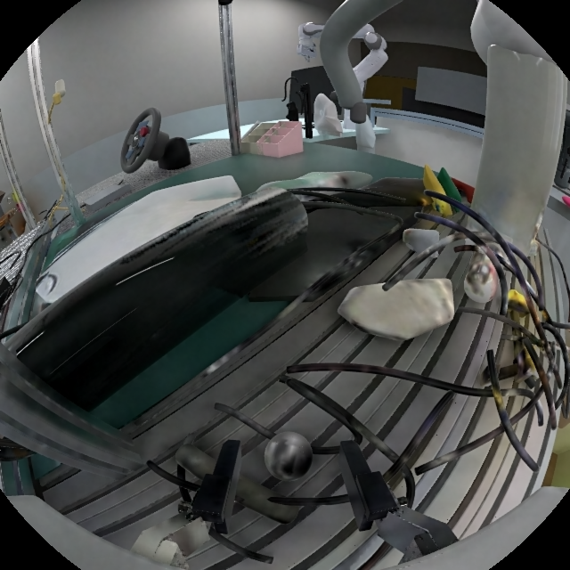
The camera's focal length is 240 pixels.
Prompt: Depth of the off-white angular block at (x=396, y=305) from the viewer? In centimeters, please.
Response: ~19.1 centimeters

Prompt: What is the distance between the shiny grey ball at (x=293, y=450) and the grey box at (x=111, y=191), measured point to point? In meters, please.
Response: ~0.853 meters

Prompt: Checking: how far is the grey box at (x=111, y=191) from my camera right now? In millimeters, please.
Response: ~605 millimeters

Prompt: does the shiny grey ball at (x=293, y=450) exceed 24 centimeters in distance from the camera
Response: No

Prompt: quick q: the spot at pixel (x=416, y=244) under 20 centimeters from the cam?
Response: No

